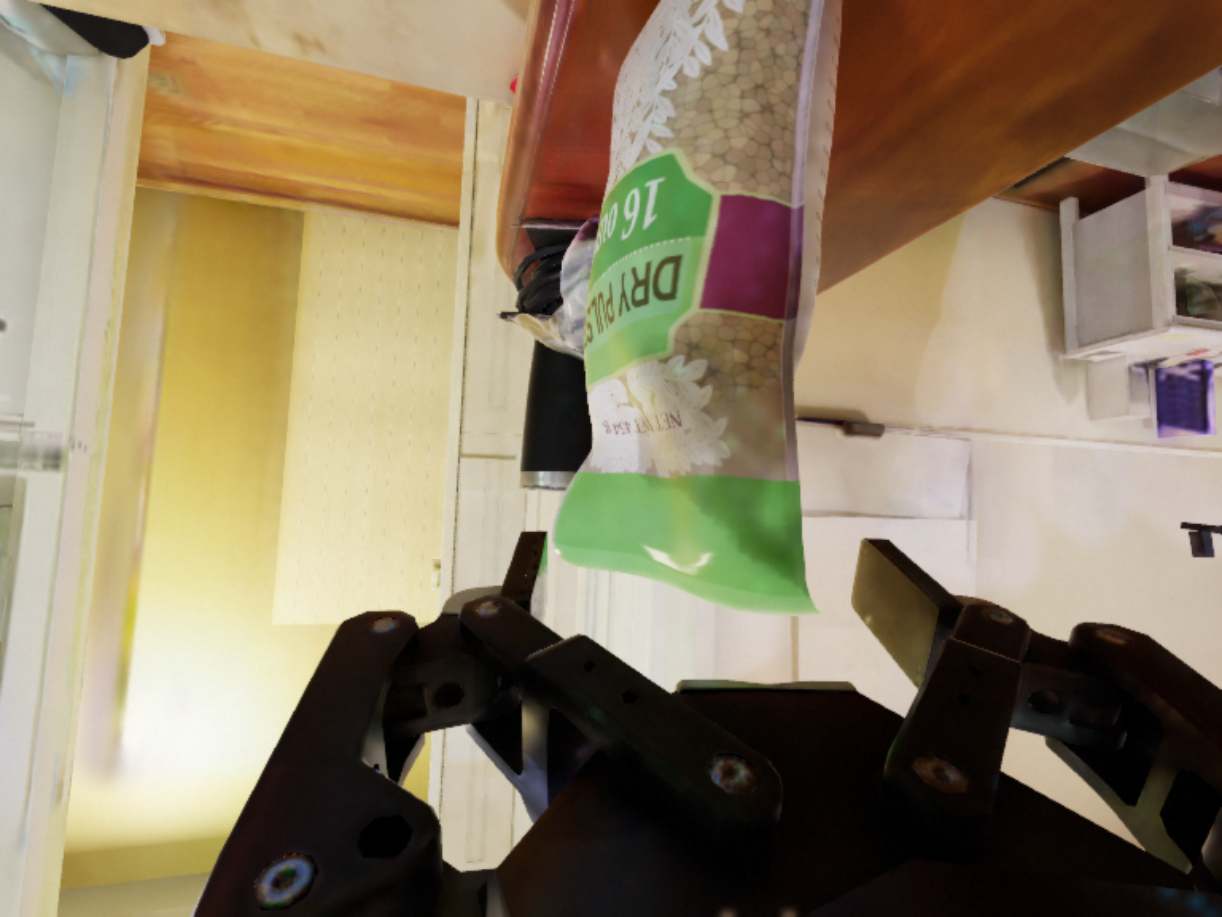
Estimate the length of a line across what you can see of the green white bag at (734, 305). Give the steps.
True size ≈ 7.2 cm
Edge pixels: (587, 302), (814, 308)
Apparent size = √((814 − 587)² + (308 − 302)²) = 227 px
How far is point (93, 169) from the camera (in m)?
1.387
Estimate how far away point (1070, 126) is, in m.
0.276
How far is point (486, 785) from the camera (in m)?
1.524
